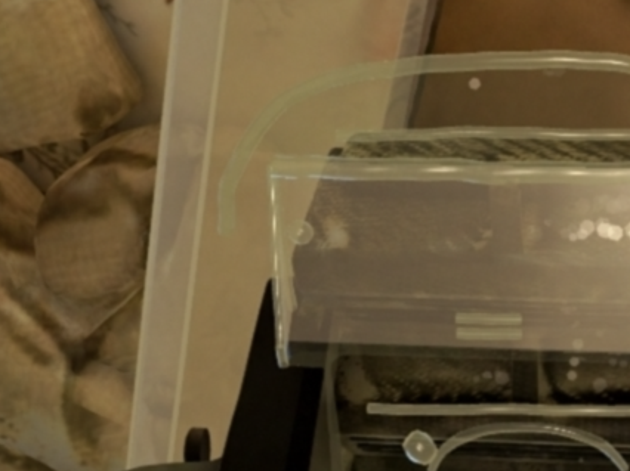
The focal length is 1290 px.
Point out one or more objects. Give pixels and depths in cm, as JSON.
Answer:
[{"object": "clear razor cartridge pack", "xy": [522, 423], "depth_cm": 12.1}]

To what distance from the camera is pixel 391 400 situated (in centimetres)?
12.4

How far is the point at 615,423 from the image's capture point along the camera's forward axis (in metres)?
0.120

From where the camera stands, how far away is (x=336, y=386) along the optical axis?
0.415 ft

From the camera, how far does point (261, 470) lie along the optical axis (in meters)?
0.105

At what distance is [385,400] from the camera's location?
12.4 cm

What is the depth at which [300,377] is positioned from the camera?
116mm

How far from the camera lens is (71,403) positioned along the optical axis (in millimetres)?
503

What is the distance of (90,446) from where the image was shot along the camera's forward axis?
506 millimetres

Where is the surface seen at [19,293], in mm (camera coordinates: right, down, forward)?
(-116, 22, 530)

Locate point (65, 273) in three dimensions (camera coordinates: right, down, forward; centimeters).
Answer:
(-9.7, 1.5, 52.6)
